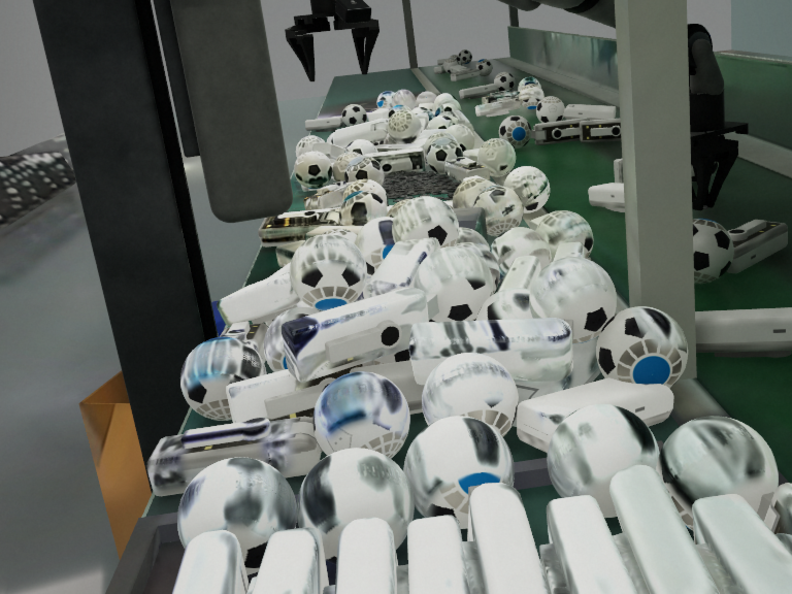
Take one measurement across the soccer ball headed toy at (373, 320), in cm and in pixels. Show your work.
Real size ~ 17.5 cm
Opposite edges: (285, 359), (489, 270)
Apparent size = sqrt((489 - 285)**2 + (359 - 270)**2) = 223 px
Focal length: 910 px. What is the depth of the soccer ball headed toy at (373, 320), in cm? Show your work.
Distance from the camera = focal length * real size / apparent size = 910 * 17.5 / 223 = 71.4 cm
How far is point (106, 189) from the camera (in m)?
1.009
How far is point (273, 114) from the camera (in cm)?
101.5
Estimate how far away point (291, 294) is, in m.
0.764
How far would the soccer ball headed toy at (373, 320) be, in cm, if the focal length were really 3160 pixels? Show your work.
Distance from the camera = focal length * real size / apparent size = 3160 * 17.5 / 223 = 248.0 cm
